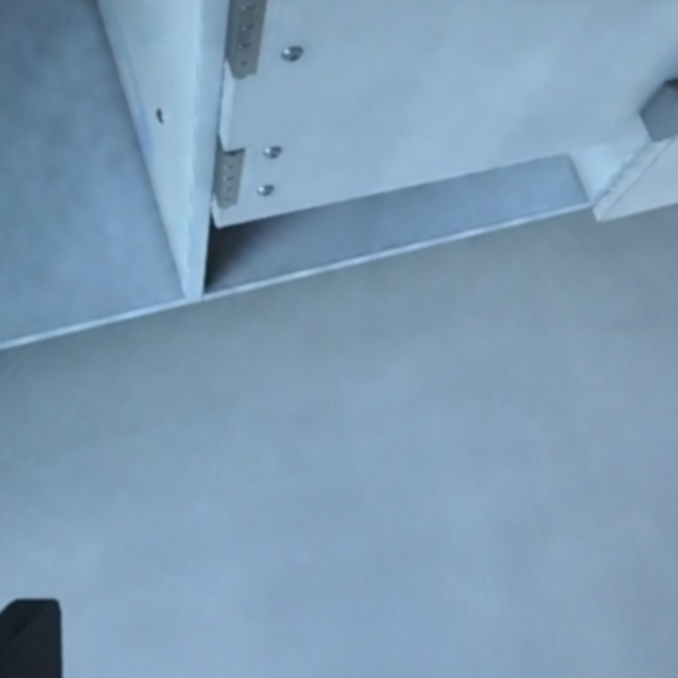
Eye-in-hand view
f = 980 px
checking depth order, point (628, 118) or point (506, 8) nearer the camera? point (506, 8)
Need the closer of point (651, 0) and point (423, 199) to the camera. point (651, 0)
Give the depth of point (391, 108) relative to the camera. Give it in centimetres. 37.3
